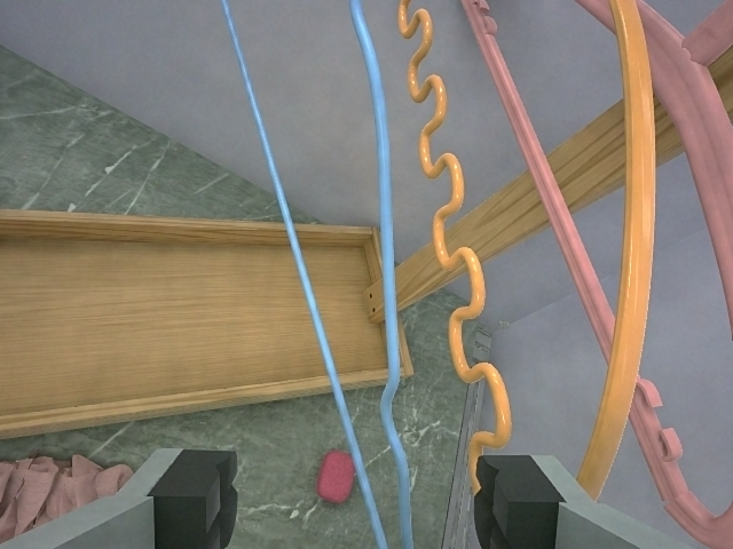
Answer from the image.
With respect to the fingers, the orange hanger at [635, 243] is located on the right.
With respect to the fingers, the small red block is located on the left.
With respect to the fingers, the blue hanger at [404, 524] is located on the right.
